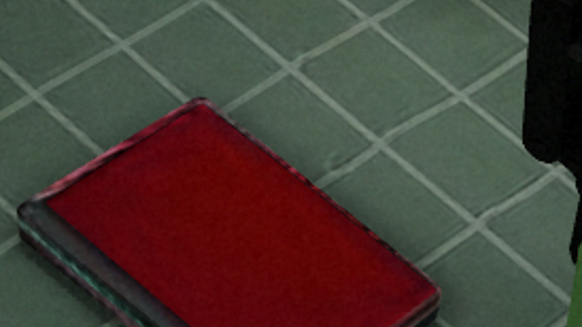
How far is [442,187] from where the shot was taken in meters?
0.78

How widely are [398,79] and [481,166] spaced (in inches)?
1.92

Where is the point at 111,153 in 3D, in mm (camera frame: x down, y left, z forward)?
(-3, 60, 763)

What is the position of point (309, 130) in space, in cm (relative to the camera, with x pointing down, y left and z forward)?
(-1.2, -0.6, 79.3)

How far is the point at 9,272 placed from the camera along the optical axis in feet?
2.44

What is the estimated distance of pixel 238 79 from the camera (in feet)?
2.65

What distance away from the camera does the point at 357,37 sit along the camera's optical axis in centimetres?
82.4

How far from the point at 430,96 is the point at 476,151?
0.03 metres

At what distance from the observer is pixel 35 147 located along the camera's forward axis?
78.1 cm

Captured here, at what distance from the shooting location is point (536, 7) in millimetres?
575

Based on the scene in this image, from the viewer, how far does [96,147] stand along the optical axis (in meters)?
0.78

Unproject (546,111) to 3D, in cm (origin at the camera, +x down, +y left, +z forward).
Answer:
(-1.4, -6.8, 59.7)

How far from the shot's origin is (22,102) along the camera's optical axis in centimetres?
79.5

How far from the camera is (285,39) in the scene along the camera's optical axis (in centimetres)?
82.2

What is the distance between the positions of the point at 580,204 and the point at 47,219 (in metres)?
0.20
